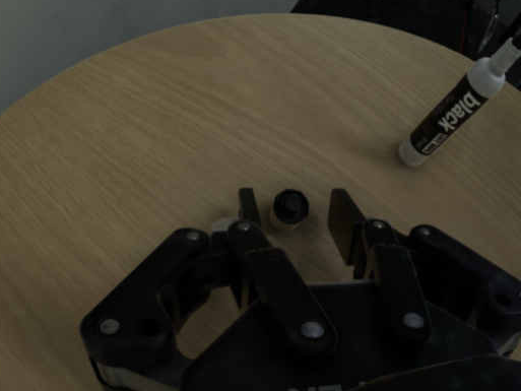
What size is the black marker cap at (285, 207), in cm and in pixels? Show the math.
True size ~ 1.8 cm
Opposite edges: (275, 197), (300, 222)
Size in the image = sqrt((300 - 275)**2 + (222 - 197)**2) = 35 px
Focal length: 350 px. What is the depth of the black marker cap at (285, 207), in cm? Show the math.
Distance from the camera = focal length * true size / size in the image = 350 * 1.8 / 35 = 18.0 cm
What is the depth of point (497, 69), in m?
0.108
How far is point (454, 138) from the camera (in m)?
0.204
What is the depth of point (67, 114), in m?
0.216
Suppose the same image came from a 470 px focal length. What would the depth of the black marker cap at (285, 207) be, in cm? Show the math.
Distance from the camera = focal length * true size / size in the image = 470 * 1.8 / 35 = 24.2 cm
